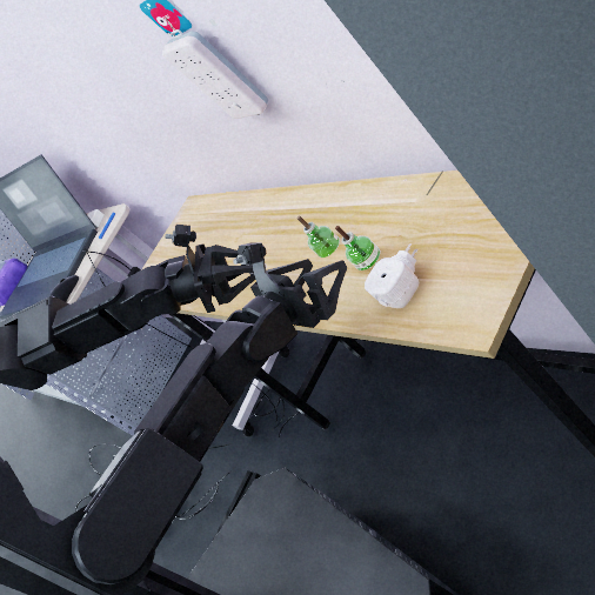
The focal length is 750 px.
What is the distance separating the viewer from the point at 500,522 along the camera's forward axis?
1522mm

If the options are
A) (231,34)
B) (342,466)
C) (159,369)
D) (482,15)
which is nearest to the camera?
(482,15)

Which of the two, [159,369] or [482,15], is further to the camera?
[159,369]

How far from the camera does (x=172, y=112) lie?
146.8 centimetres

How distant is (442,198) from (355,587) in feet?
2.382

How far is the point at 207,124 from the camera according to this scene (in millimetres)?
1449

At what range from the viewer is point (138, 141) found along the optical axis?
5.421 ft

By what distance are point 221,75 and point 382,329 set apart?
19.36 inches

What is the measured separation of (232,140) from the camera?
4.805ft

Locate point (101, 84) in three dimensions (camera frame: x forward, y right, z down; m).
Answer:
(1.490, -0.386, -0.420)

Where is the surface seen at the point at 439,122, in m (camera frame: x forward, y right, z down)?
(0.496, 0.093, -0.115)

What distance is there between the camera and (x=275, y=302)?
0.985 meters

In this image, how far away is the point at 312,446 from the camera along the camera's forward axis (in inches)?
79.24

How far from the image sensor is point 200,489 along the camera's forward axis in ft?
7.276

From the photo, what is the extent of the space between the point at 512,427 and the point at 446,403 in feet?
0.647

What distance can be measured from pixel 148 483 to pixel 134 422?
73.38 inches

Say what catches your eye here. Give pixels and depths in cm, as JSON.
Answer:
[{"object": "white power strip", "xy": [227, 87], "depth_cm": 123.5}, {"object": "white mosquito repellent heater", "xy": [396, 269], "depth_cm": 103.3}, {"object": "green liquid bottle", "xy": [318, 242], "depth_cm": 122.8}]

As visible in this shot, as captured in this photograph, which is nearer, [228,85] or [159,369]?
[228,85]
